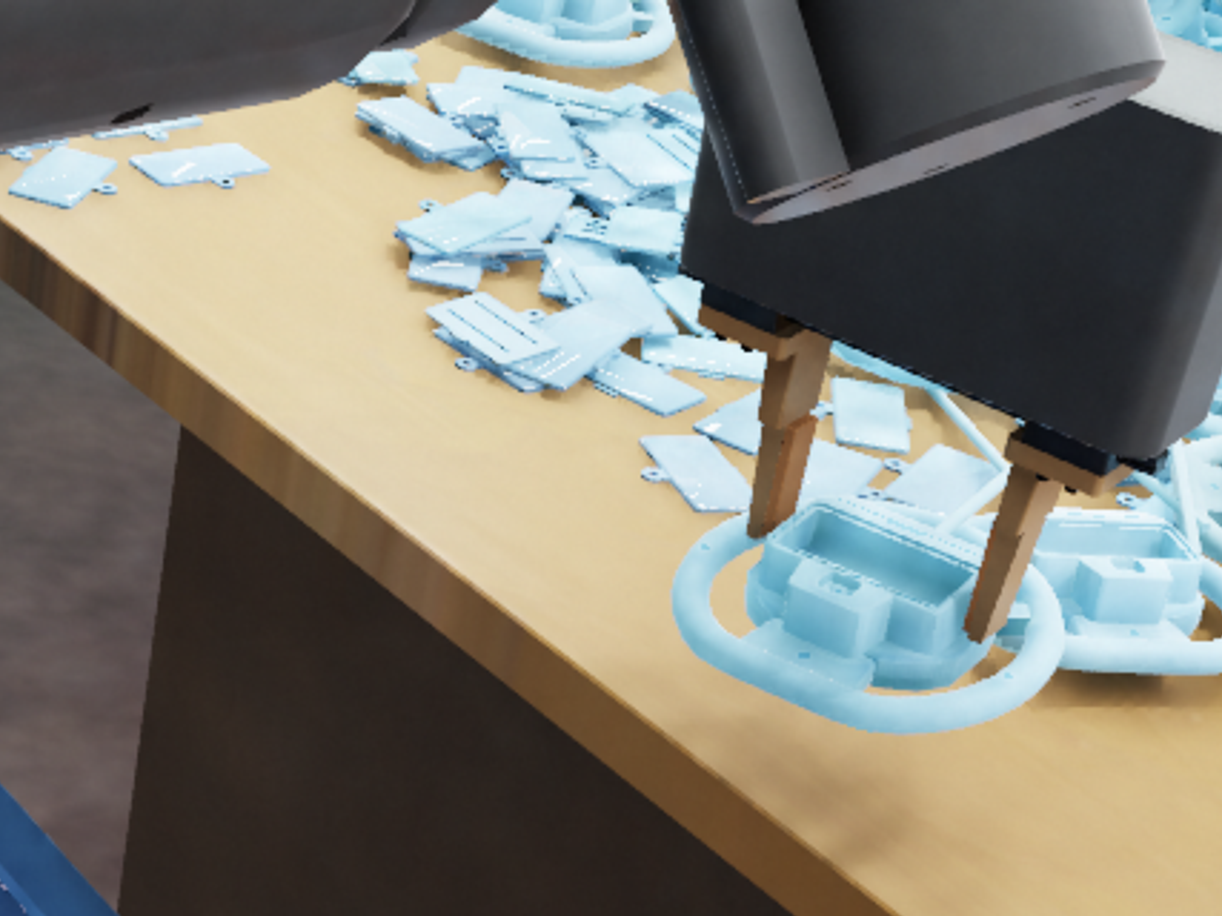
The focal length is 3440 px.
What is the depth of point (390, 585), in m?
1.06
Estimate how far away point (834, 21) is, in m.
0.48
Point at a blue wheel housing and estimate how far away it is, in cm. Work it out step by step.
Pixel: (848, 579)
Edges: (686, 643), (1050, 588)
Size in pixels = √((1050 − 686)² + (643 − 588)²) = 368 px
Actual size ≈ 10.4 cm
Distance = focal length × actual size ÷ size in pixels = 3440 × 10.4 ÷ 368 = 97.2 cm
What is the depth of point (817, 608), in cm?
90.9
